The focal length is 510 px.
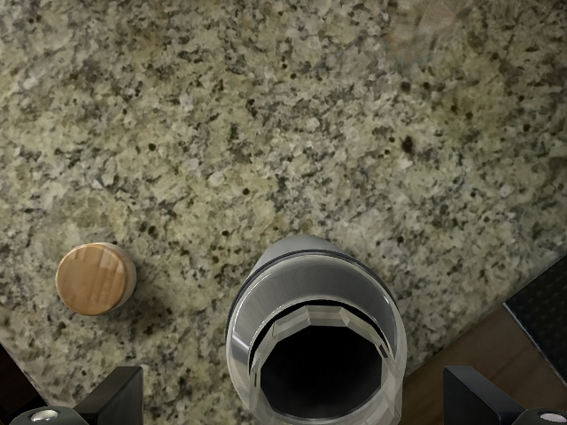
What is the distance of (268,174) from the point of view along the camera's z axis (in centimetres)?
37.0

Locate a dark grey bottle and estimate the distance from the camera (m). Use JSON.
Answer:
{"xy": [314, 333], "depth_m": 0.356}

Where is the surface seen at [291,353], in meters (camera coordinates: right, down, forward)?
(0.004, 0.083, 0.302)

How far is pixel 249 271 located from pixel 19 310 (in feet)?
0.556

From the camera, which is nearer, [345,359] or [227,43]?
[345,359]

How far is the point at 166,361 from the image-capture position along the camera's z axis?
0.370 metres

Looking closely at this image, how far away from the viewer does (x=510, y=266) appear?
1.206 ft

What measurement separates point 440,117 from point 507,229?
9.4 cm

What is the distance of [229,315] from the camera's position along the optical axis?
20.6 centimetres

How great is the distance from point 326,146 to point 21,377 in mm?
1246

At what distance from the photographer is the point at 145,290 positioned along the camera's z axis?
0.370m

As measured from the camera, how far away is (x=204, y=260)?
37.0 cm

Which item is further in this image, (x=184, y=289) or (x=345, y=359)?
(x=184, y=289)

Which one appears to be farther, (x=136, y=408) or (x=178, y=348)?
(x=178, y=348)

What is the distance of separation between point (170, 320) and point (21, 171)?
0.153 m

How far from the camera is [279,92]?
1.213ft

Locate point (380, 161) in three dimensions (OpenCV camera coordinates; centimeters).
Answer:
(7.0, -3.7, 36.9)

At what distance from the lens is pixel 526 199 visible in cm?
36.8
